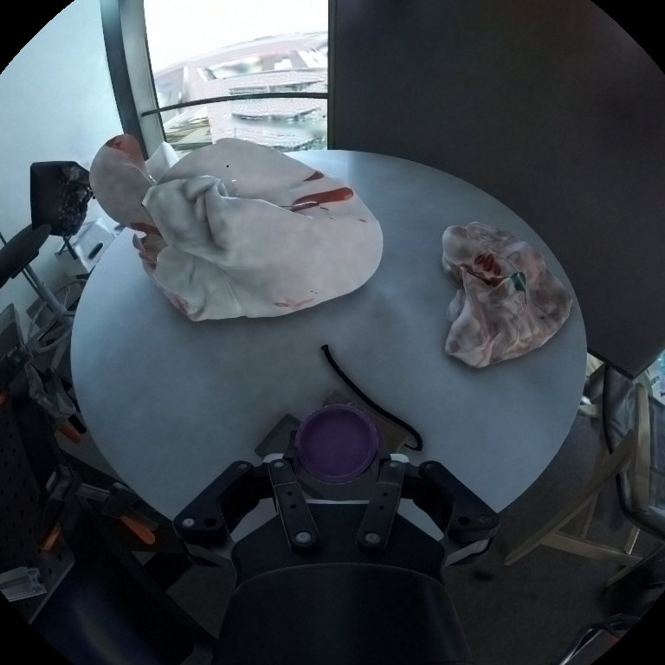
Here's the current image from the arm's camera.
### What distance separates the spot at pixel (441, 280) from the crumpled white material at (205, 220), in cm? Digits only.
35.7

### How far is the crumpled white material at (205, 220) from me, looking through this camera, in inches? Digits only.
7.1

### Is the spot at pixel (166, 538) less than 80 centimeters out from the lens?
Yes.

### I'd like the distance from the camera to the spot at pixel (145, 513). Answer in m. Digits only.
0.371

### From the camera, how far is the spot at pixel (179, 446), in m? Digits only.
0.266

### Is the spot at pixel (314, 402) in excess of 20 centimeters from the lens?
Yes.

